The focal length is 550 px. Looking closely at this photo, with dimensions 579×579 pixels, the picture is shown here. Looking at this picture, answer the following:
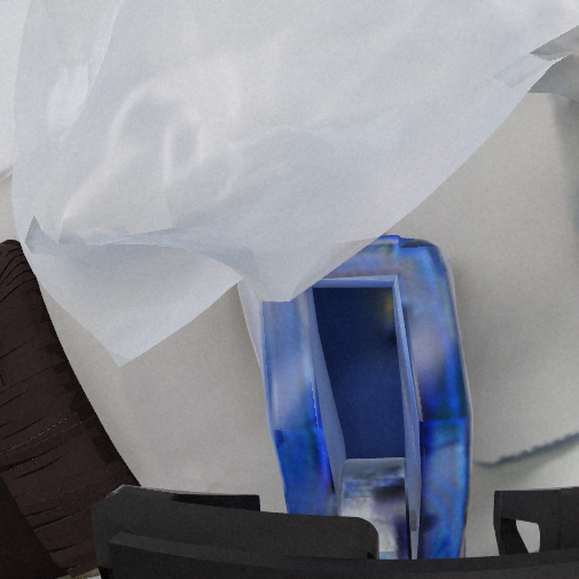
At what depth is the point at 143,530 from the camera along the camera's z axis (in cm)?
12.1

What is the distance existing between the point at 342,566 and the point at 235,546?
0.087 feet

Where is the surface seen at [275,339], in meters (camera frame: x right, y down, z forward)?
(-0.005, 0.016, 0.180)

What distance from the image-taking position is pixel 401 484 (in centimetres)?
16.8

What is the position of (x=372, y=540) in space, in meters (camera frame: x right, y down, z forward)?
(0.016, 0.057, 0.114)

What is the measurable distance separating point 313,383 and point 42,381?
0.535ft

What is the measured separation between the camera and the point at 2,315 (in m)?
0.26

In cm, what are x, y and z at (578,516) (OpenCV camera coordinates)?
(6.7, 5.9, 11.4)

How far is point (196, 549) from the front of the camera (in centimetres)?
10.5

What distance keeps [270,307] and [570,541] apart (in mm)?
118

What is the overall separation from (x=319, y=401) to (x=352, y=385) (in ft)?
0.22

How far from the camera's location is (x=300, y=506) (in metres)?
0.17

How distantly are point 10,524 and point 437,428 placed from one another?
0.813 ft

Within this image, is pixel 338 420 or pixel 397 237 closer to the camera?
pixel 397 237

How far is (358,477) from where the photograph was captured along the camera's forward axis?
0.570 ft

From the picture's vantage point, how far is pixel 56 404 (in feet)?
0.86

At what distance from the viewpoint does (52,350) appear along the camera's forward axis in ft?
0.88

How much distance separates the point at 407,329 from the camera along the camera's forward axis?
17.1 cm

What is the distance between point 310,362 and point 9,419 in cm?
18.3
